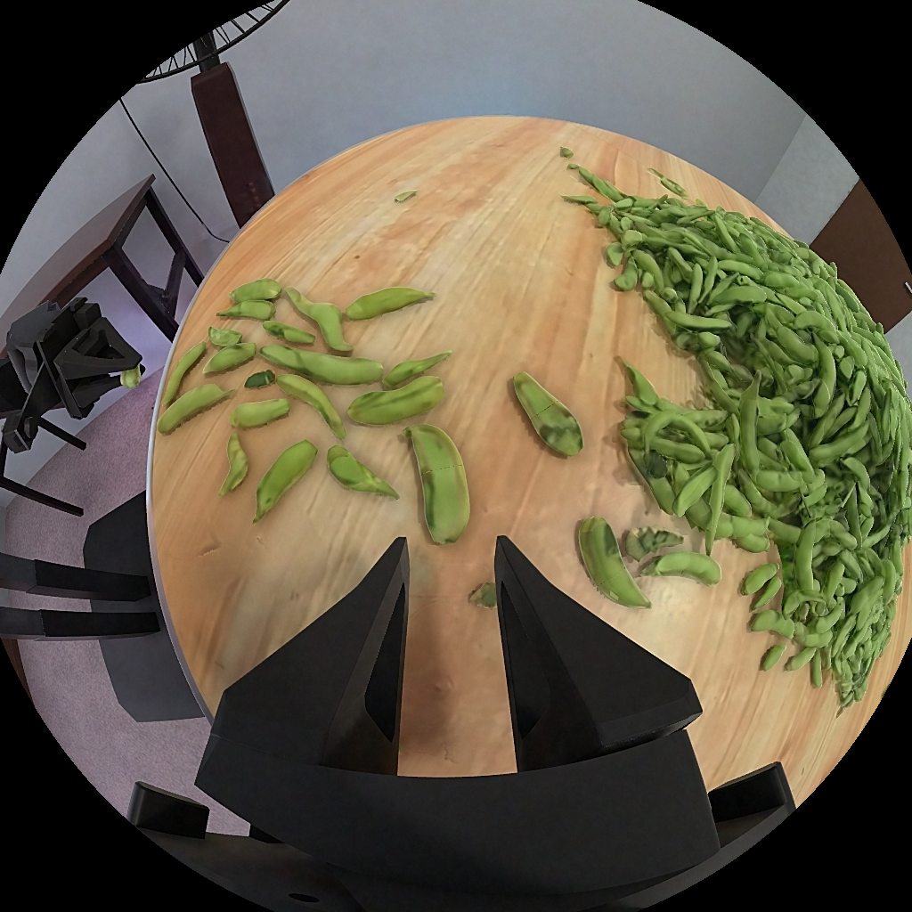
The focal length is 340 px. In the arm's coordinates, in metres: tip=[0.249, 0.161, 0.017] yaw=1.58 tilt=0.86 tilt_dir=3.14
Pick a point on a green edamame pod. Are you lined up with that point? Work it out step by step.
Green edamame pod: at (447, 484)
Spot straight below the gripper: (449, 556)
Error right in the picture ≈ -0.001 m
Error up in the picture ≈ 0.032 m
Picture right, in the arm's axes = (cos(yaw), sin(yaw)) = (cos(1.58), sin(1.58)) = (-0.009, 1.000)
Picture up, in the arm's axes = (-sin(yaw), cos(yaw)) = (-1.000, -0.009)
Move = error right × picture right + error up × picture up = -0.001 × (-0.009, 1.000) + 0.032 × (-1.000, -0.009) = (-0.032, -0.001) m
New position = tip + move = (0.249, 0.161) + (-0.032, -0.001) = (0.217, 0.160) m
Length of the move = √((-0.032)² + (-0.001)²) = 0.032 m
Lined up (within 0.02 m)? 0.032 ≥ 0.02, so no
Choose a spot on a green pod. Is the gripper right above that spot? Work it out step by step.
Green pod: at (191, 403)
Spot straight below the gripper: (449, 556)
Error right in the picture ≈ -0.157 m
Error up in the picture ≈ 0.080 m
Picture right, in the arm's axes = (cos(yaw), sin(yaw)) = (cos(1.58), sin(1.58)) = (-0.009, 1.000)
Picture up, in the arm's axes = (-sin(yaw), cos(yaw)) = (-1.000, -0.009)
Move = error right × picture right + error up × picture up = -0.157 × (-0.009, 1.000) + 0.080 × (-1.000, -0.009) = (-0.079, -0.158) m
New position = tip + move = (0.249, 0.161) + (-0.079, -0.158) = (0.170, 0.003) m
Length of the move = √((-0.079)² + (-0.158)²) = 0.177 m
Lined up (within 0.02 m)? 0.177 ≥ 0.02, so no
